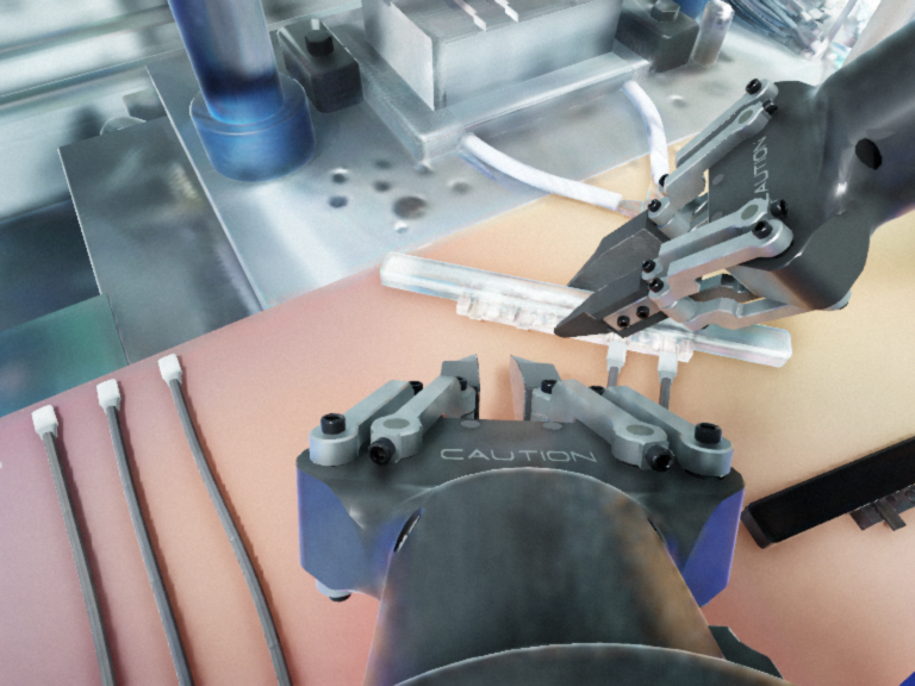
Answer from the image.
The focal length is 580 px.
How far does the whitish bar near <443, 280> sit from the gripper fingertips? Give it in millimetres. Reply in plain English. Straight-line range from the fingertips to the whitish bar near <443, 280>: 65 millimetres.
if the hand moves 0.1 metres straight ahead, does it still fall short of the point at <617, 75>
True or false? true
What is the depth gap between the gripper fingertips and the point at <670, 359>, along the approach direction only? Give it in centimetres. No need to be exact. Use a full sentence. The axial distance from the jaws to the point at <670, 359> is 3 centimetres.
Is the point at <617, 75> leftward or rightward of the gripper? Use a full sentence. From the hand's current position, the point at <617, 75> is to the right.
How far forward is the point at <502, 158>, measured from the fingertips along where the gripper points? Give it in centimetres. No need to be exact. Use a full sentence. The forward offset of the point at <502, 158> from the gripper's fingertips along the approach axis is 13 centimetres.
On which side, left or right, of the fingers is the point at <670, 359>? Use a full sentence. To bring the tool in line with the point at <670, 359>, nudge it right.
